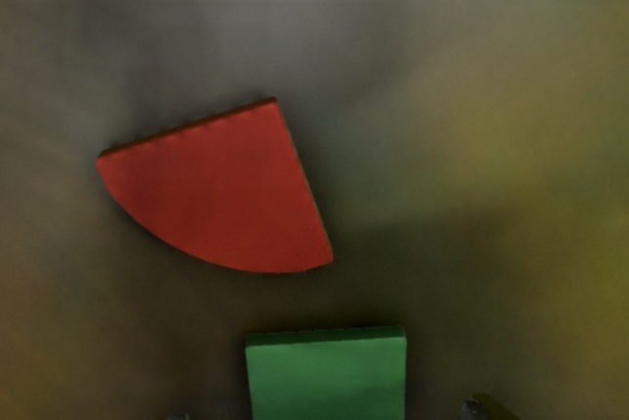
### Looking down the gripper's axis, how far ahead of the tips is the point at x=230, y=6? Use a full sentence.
Projected onto the approach axis, the distance from the fingertips to the point at x=230, y=6 comes to 1.0cm.

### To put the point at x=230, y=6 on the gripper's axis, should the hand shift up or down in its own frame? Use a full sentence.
For pointing at the point at x=230, y=6, the required vertical shift in the tool frame is up.

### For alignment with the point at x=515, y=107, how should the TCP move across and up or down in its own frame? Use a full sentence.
The alignment correction needed for the point at x=515, y=107 in gripper coordinates is 2.7cm to the right and 4.9cm up.

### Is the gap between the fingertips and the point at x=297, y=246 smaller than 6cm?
yep

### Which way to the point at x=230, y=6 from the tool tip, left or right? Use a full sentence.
To reach the point at x=230, y=6, the hand has to go left.

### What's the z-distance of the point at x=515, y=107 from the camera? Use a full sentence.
The z-distance from the camera to the point at x=515, y=107 is 8.6cm.

